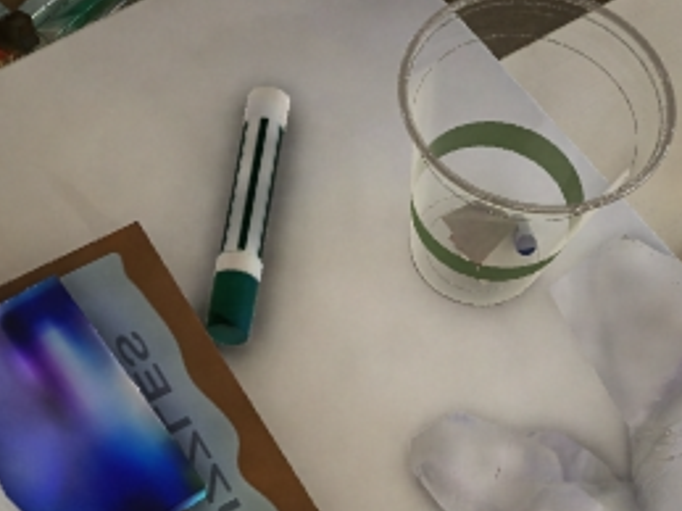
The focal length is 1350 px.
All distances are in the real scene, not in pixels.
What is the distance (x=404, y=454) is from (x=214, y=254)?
11.4 centimetres

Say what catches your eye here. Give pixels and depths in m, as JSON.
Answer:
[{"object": "marker", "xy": [248, 169], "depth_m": 0.561}, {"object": "clear plastic cup", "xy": [493, 67], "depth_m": 0.527}]

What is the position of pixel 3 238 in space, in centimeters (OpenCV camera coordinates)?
(-14.0, -0.8, 55.2)

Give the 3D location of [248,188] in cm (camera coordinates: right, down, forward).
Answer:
(-3.8, -2.8, 55.6)

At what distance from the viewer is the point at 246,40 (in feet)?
2.016

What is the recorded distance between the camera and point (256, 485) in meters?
0.459

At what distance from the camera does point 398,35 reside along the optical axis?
62.4 centimetres

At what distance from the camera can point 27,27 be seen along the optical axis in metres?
0.843

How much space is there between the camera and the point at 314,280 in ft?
1.832

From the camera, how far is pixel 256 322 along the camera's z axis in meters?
0.546

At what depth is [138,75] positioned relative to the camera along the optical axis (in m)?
0.599

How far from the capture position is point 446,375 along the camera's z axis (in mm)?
544
